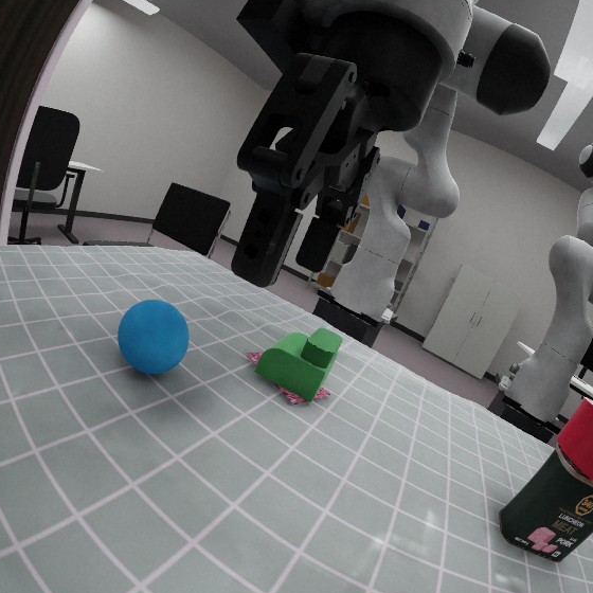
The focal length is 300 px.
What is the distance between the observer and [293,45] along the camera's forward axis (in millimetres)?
148

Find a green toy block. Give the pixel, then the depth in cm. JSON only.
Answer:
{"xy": [288, 363], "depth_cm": 27.9}

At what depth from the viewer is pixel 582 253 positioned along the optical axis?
41.8 cm

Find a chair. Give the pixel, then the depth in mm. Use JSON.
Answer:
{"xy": [182, 221], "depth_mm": 1434}

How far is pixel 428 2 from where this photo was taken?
0.315 ft

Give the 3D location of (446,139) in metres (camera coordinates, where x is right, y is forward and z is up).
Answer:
(0.336, 0.572, 0.363)

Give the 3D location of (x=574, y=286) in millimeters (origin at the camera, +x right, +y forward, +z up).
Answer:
(564, 435, 29)

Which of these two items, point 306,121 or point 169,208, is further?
point 169,208

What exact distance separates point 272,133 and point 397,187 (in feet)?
2.011

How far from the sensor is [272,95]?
10.0 centimetres

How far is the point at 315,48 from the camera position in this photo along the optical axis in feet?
0.533

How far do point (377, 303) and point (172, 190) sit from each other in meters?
1.313

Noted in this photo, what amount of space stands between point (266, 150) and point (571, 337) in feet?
2.213

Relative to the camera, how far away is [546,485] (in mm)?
149

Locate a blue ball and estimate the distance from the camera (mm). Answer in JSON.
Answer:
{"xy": [161, 335], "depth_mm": 206}

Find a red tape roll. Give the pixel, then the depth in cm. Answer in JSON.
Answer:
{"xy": [591, 425], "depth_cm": 13.7}

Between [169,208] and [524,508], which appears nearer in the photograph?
[524,508]

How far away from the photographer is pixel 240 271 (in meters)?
0.139

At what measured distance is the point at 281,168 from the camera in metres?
0.101

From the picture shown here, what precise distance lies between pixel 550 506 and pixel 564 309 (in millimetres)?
503

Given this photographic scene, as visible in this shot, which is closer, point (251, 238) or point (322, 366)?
point (251, 238)
